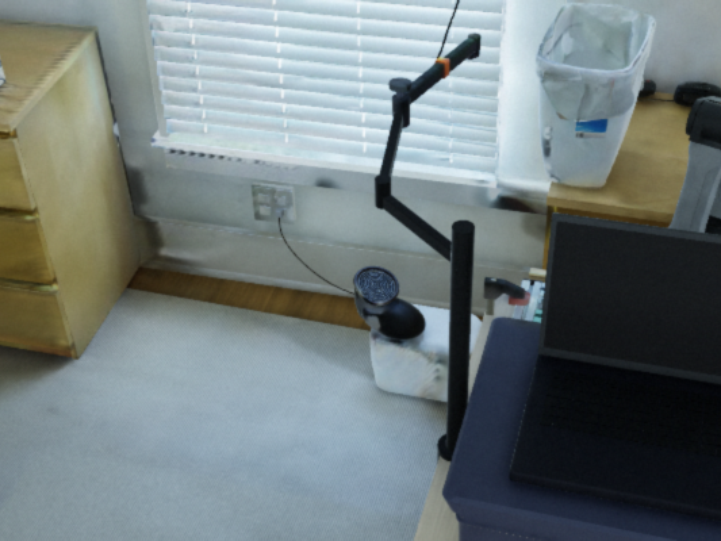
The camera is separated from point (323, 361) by 3.15 meters.
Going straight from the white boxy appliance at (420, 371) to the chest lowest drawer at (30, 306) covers 1.02 meters.
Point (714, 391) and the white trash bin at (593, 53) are 0.98 meters apart.
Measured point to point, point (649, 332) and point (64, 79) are 1.75 meters apart.
